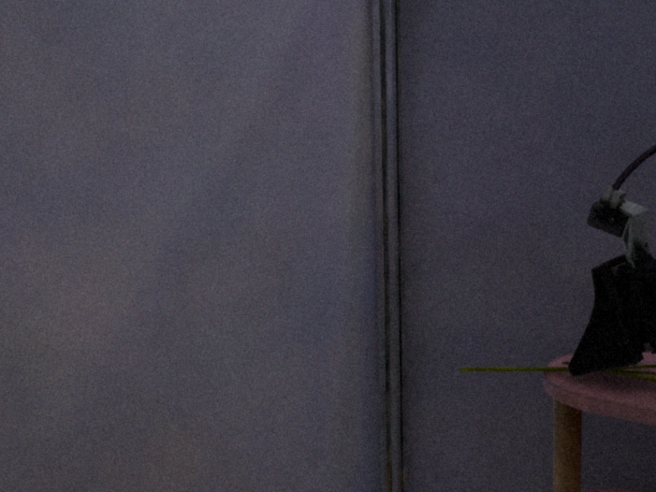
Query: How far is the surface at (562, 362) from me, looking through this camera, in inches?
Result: 40.7 in
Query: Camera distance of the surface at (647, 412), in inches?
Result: 35.1 in
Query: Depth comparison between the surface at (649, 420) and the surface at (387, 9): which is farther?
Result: the surface at (387, 9)
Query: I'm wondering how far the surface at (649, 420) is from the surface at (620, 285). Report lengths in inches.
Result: 5.1 in
